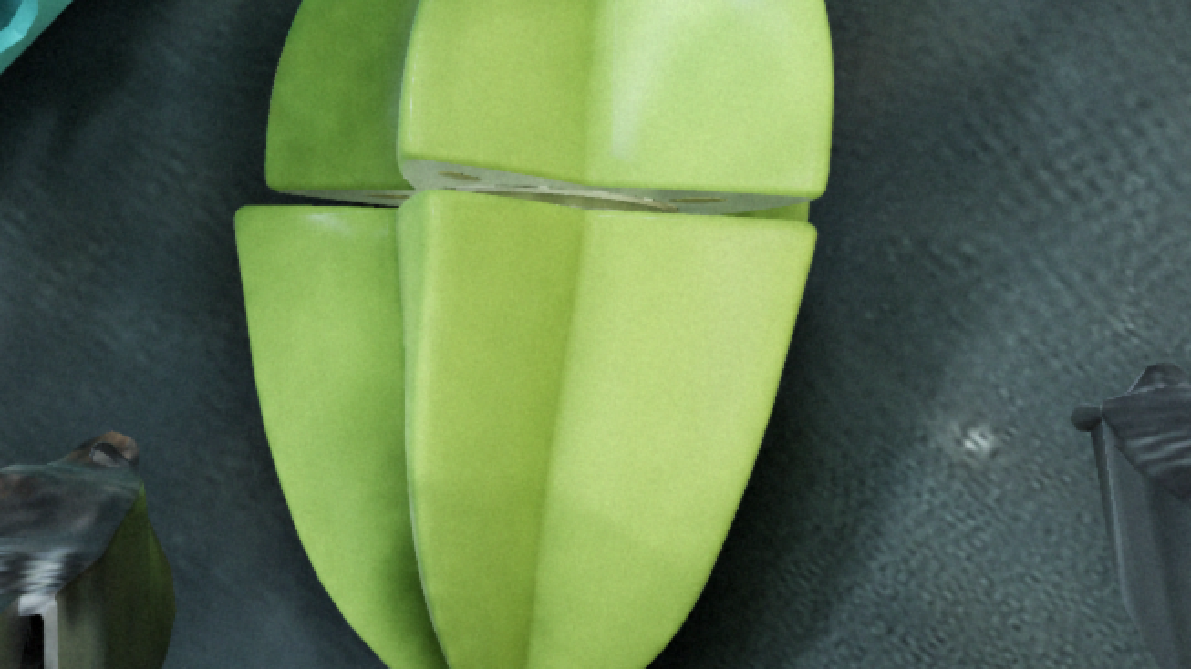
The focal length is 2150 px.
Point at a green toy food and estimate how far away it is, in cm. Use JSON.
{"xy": [449, 378], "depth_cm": 16.6}
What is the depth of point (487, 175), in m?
0.172
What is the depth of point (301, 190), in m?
0.190
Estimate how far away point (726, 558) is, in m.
0.197
